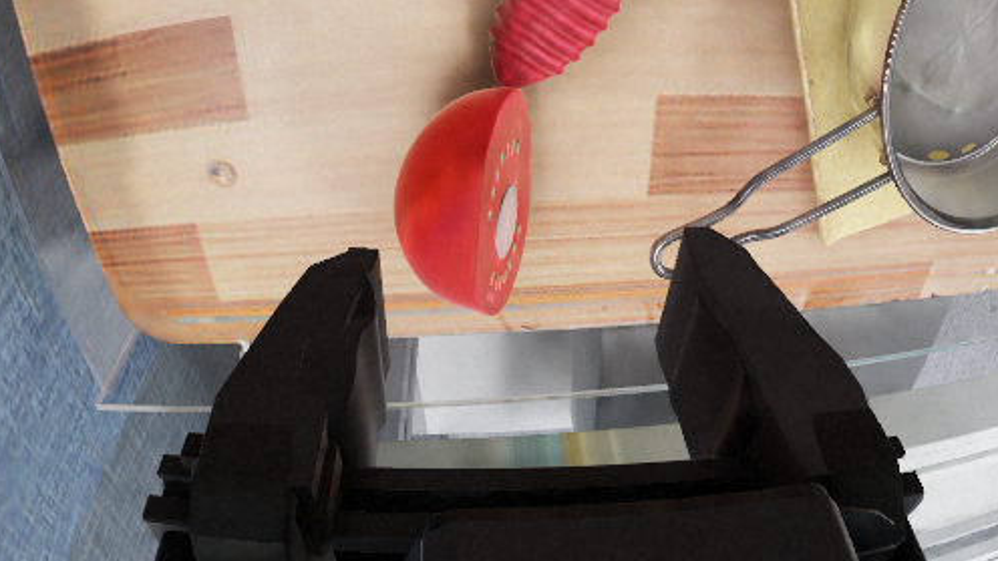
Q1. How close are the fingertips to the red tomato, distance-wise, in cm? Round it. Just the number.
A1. 3

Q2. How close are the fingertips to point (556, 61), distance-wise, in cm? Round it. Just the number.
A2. 7

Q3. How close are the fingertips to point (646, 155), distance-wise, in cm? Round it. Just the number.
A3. 9

